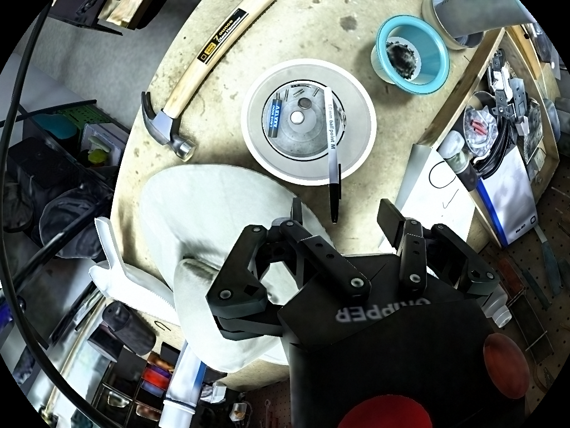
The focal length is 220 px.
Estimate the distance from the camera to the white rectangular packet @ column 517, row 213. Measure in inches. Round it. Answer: approx. 8in
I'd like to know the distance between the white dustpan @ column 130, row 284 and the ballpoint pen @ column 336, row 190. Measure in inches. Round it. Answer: approx. 19in
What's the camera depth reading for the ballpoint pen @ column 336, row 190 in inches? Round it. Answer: approx. 7in
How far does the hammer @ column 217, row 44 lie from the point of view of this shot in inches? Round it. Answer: approx. 7in
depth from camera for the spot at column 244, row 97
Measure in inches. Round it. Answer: approx. 9in
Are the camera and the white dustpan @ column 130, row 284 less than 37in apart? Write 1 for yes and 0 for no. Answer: 1
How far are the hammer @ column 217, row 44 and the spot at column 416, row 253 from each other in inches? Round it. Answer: approx. 10in
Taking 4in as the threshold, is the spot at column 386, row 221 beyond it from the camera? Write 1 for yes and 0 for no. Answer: 1
